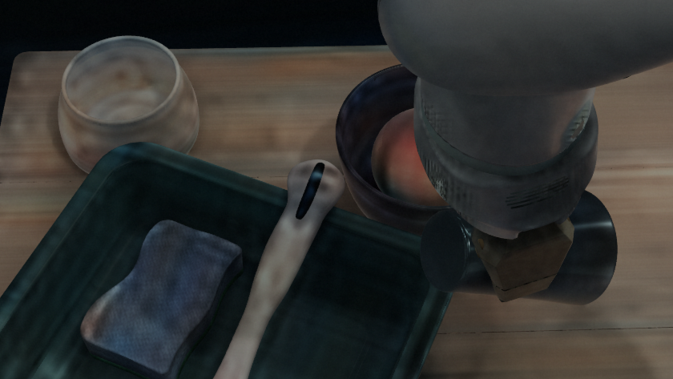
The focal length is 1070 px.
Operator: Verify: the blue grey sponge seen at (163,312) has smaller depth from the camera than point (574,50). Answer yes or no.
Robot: no
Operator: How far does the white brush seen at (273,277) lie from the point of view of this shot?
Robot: approximately 0.729 m
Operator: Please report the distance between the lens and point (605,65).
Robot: approximately 0.364 m
